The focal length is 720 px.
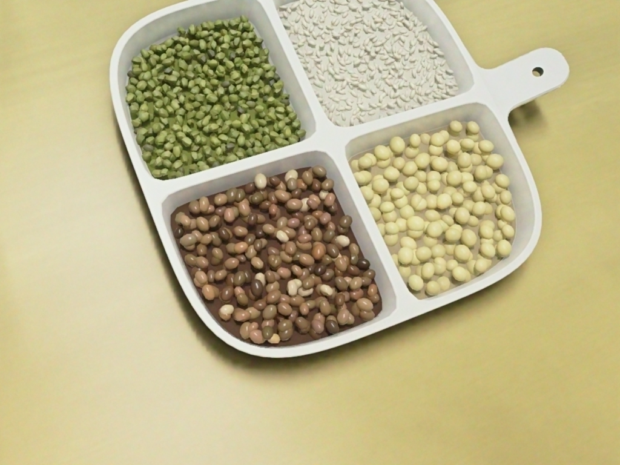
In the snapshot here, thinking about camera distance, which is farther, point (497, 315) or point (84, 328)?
point (497, 315)

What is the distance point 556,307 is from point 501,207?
1.97 inches

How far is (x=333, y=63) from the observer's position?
32.3 cm

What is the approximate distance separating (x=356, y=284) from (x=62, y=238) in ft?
0.384

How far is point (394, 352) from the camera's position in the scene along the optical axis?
29.3 centimetres

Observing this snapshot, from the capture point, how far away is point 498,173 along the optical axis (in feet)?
1.058

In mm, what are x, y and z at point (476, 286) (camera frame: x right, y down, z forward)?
(66, 22, 287)

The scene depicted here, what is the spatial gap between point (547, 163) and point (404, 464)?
15.6 cm

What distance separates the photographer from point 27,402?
0.855 feet

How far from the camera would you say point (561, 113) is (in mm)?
352

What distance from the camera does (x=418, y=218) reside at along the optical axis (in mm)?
300

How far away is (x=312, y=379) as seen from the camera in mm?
283

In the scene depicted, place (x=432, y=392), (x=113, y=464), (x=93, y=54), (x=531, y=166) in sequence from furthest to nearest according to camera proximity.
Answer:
(x=531, y=166) > (x=93, y=54) > (x=432, y=392) > (x=113, y=464)

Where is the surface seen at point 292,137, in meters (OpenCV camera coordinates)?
(-0.007, -0.040, 0.306)

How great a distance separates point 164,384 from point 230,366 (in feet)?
0.084

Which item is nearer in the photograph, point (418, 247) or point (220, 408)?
point (220, 408)

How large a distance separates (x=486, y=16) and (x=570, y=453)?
21.3 centimetres

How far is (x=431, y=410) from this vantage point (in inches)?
11.30

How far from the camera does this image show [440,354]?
0.972 ft

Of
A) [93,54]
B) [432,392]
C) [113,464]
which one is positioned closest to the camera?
[113,464]

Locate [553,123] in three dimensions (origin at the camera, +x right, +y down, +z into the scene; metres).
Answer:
(0.118, -0.053, 0.349)

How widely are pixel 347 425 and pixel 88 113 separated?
168 millimetres
